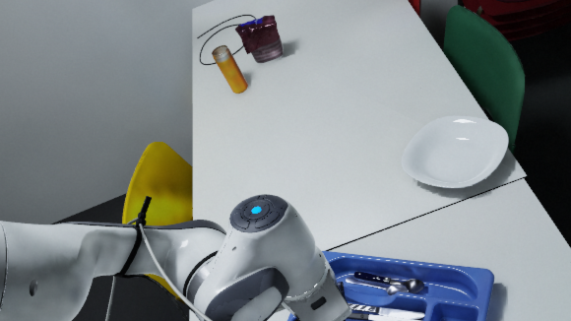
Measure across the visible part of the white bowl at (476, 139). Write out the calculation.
True size ≈ 21.8 cm
Edges: (403, 151), (506, 151)
Apparent size = 506 - 403 = 103 px
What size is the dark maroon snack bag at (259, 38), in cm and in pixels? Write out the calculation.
True size ≈ 14.1 cm
Edges: (253, 19), (267, 61)
Apparent size = √((267 - 253)² + (61 - 19)²) = 44 px
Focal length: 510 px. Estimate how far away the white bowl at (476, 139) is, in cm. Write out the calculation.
Distance from the camera = focal length × true size / apparent size = 510 × 21.8 / 103 = 107.9 cm
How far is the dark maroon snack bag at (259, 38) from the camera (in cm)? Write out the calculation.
Distance from the camera = focal length × true size / apparent size = 510 × 14.1 / 44 = 163.4 cm
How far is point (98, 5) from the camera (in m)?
2.021
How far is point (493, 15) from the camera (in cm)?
172.1
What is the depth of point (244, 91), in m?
1.558
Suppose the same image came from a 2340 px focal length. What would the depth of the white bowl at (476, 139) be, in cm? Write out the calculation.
Distance from the camera = focal length × true size / apparent size = 2340 × 21.8 / 103 = 495.3 cm
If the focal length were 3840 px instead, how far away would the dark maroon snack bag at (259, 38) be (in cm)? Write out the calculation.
Distance from the camera = focal length × true size / apparent size = 3840 × 14.1 / 44 = 1230.5 cm
